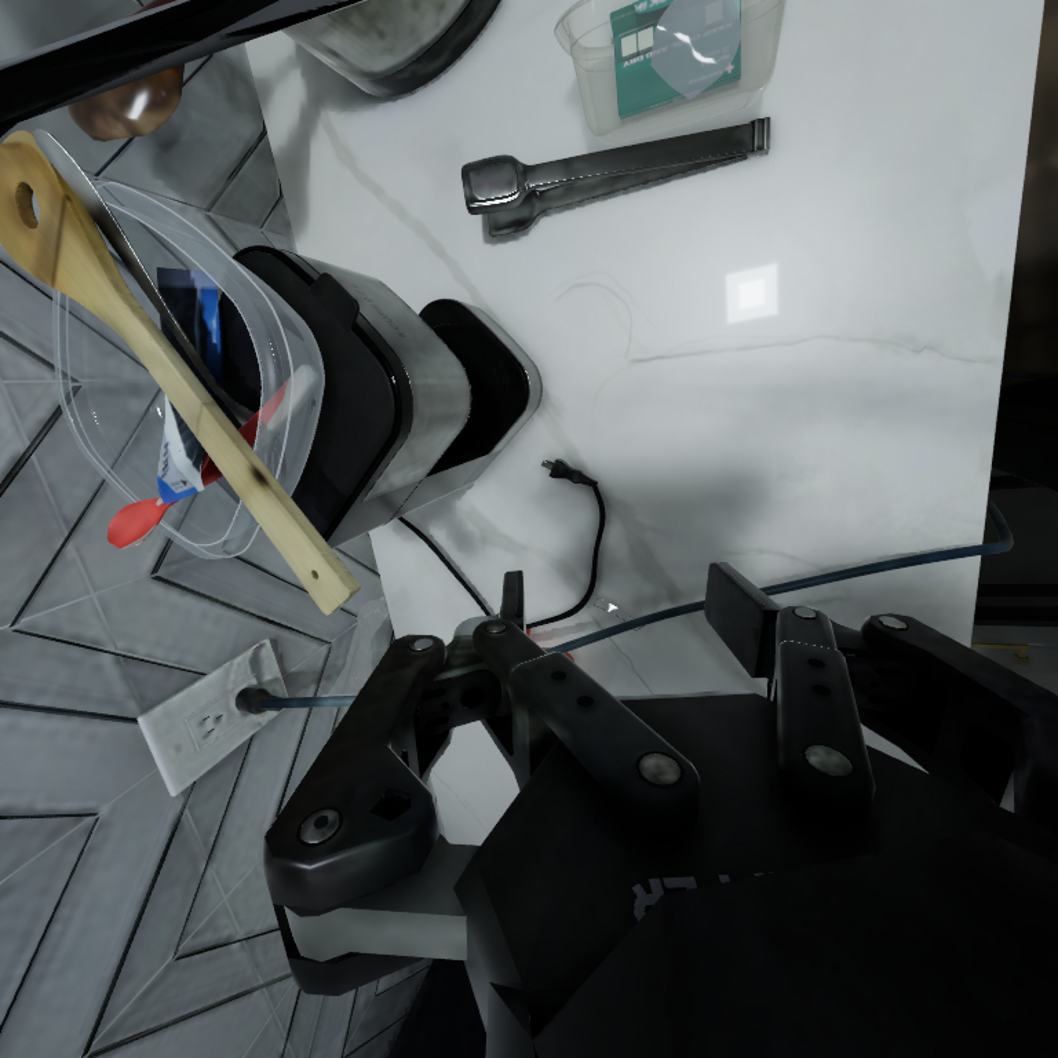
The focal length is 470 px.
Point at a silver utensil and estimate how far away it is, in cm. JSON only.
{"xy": [492, 179], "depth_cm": 37.5}
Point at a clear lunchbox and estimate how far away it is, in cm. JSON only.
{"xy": [262, 309], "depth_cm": 20.8}
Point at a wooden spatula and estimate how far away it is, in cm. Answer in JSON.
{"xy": [86, 256], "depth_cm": 22.6}
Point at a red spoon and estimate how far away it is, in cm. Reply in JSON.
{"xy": [137, 521], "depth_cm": 28.3}
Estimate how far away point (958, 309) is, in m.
0.360
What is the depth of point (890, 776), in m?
0.075
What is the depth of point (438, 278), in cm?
48.7
